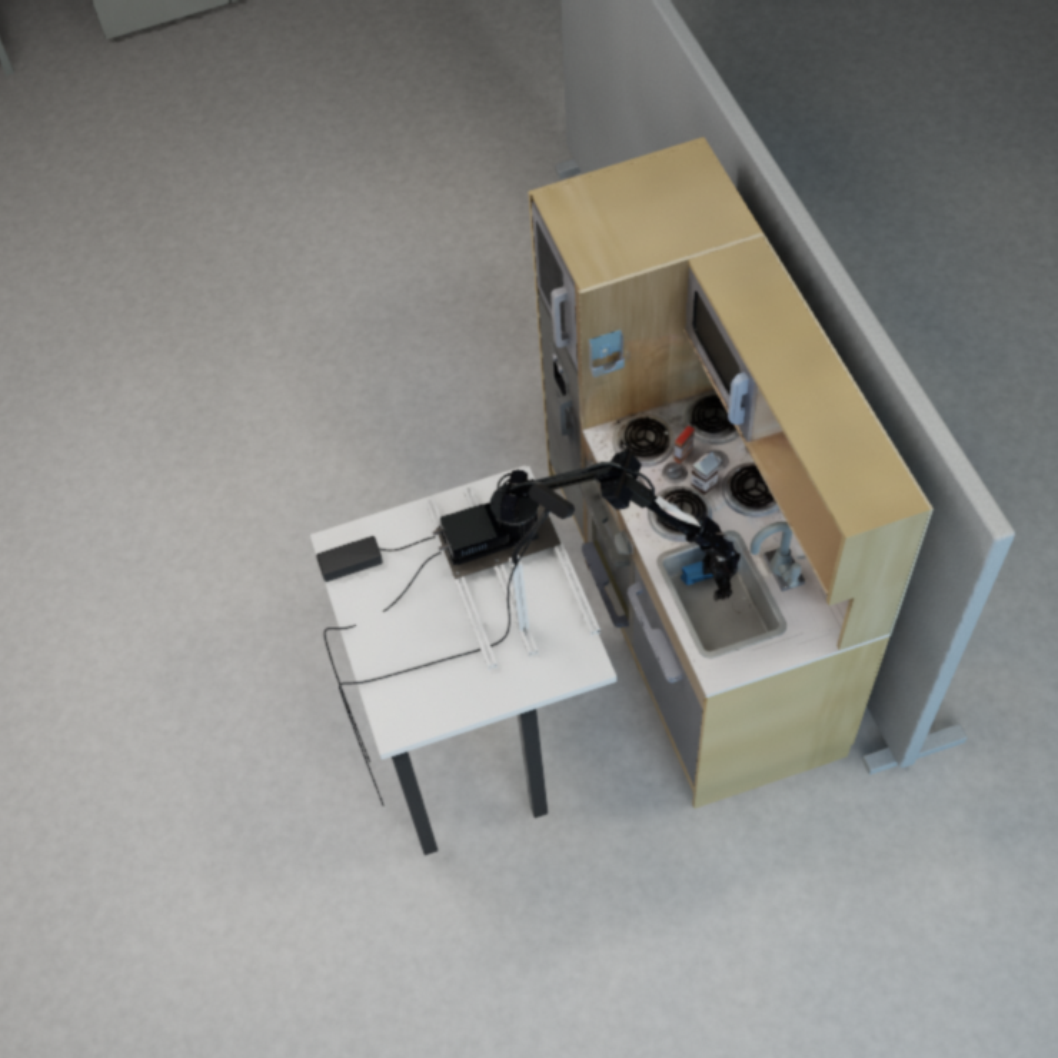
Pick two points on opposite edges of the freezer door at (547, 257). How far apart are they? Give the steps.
True size ≈ 32.1 cm
Endpoints: (531, 205), (577, 355)
Size in the image = √((577 - 531)² + (355 - 205)²) = 157 px
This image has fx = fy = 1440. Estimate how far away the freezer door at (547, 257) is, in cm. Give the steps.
Depth = focal length × true size / size in the image = 1440 × 32.1 / 157 = 294.4 cm
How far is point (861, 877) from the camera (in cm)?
319.6
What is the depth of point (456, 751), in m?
3.467
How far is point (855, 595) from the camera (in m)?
2.643
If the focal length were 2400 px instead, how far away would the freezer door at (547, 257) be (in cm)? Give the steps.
Depth = focal length × true size / size in the image = 2400 × 32.1 / 157 = 490.7 cm
